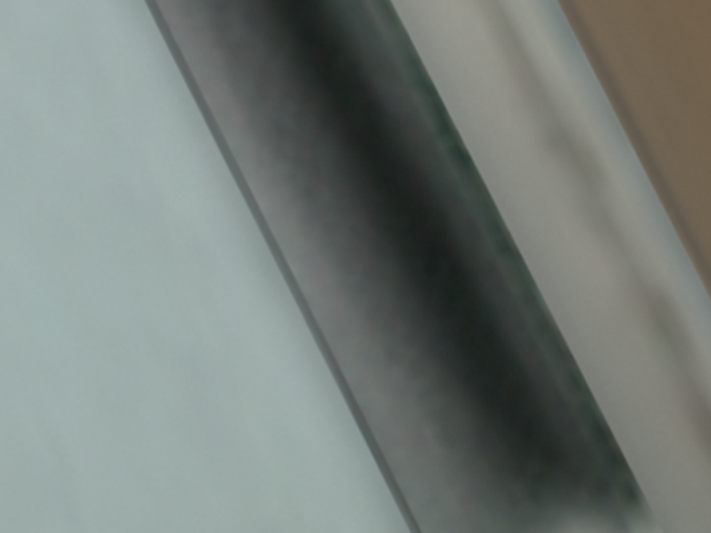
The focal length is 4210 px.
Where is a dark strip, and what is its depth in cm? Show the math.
Location: (350, 71)
Edges: (195, 101), (392, 1)
Size in the image = √((392 − 195)² + (101 − 1)²) = 221 px
Physical size ≈ 2.0 cm
Depth = focal length × physical size / size in the image = 4210 × 2.0 / 221 = 38.1 cm
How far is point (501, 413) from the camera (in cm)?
37.2
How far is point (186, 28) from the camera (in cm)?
38.2
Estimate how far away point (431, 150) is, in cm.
37.8
